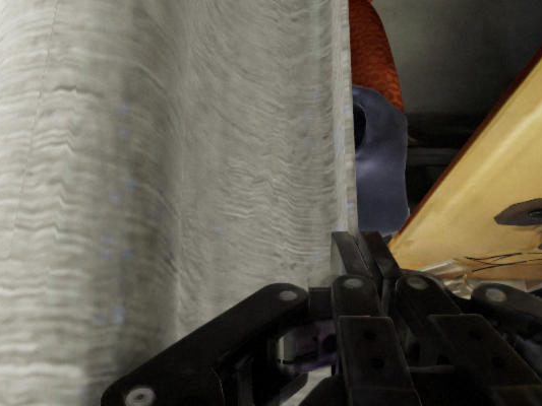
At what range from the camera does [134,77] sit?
13.1 centimetres

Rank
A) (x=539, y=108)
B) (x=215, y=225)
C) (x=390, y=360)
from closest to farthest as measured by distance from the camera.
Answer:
(x=390, y=360)
(x=215, y=225)
(x=539, y=108)

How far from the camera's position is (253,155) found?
0.253m

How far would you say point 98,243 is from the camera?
0.359ft

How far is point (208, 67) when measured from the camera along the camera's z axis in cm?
24.9

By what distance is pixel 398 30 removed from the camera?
186.2cm

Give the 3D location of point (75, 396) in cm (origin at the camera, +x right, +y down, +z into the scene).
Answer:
(-4.0, 4.0, 9.6)

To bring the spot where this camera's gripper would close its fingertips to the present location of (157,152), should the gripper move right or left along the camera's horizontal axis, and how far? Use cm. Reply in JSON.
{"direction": "left", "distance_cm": 6.2}

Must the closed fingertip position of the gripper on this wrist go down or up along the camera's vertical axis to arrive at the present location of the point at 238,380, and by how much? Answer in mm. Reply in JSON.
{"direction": "down", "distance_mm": 19}

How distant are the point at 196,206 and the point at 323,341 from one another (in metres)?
0.108

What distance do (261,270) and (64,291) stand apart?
0.136 metres

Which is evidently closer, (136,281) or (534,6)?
(136,281)

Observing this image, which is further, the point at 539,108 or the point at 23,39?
the point at 539,108

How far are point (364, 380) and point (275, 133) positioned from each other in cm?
19.3

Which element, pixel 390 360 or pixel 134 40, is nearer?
pixel 390 360

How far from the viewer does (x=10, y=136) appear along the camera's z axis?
115mm

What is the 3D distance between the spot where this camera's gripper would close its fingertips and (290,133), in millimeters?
121

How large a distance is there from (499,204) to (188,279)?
151.6cm

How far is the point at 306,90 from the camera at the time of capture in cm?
29.5

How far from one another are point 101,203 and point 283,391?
65 mm

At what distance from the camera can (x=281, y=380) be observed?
122mm

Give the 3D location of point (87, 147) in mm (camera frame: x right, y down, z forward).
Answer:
(-45, -14, 116)

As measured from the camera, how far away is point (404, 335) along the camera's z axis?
0.424 feet

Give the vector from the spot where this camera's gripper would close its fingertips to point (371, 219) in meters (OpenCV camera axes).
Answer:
(0.141, 0.009, 0.638)

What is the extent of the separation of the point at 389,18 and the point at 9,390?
1925 millimetres

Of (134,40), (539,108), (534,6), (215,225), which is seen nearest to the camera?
(134,40)

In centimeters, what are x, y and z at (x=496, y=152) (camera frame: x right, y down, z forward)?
(56.5, -12.6, 121.2)
